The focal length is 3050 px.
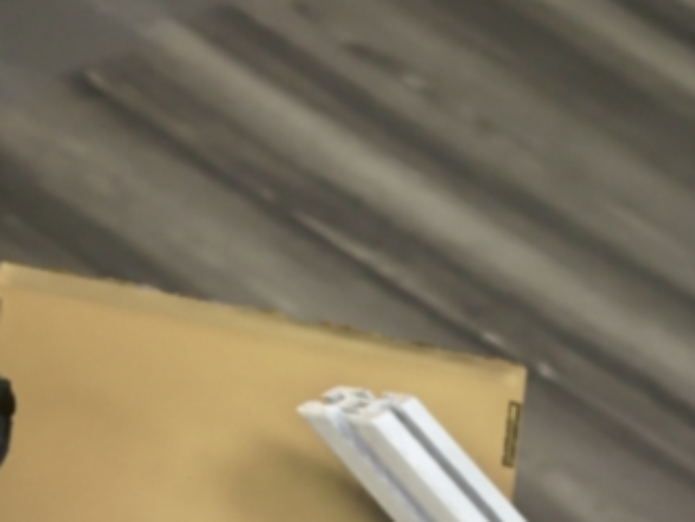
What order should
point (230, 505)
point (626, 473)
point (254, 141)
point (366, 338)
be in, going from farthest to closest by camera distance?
1. point (254, 141)
2. point (626, 473)
3. point (366, 338)
4. point (230, 505)

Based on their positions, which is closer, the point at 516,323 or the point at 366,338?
the point at 366,338

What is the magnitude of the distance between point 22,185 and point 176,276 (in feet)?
0.64

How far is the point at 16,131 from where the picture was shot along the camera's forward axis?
3229 millimetres

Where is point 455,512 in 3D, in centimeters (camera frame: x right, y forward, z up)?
(5.5, 155.8, -12.9)

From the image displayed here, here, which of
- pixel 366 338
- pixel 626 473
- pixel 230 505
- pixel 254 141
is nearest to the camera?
pixel 230 505

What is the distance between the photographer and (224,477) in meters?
1.61

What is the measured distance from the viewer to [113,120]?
326.9cm

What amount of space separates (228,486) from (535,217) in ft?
5.58

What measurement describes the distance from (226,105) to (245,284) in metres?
0.28

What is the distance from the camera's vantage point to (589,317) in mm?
3180

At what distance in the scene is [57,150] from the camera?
3.22 meters

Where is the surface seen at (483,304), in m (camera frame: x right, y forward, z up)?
(0.142, 3.165, -0.045)

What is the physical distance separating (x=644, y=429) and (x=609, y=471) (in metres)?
0.07

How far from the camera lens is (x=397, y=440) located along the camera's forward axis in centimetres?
157.2

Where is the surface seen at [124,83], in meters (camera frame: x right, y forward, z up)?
(-0.242, 3.316, 0.193)

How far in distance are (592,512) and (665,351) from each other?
0.26 metres

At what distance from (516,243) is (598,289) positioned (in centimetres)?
10.2

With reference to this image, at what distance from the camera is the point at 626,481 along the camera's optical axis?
3016mm

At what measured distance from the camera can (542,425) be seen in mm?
3052

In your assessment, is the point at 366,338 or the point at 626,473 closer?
the point at 366,338

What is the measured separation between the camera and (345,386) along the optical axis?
5.497 feet
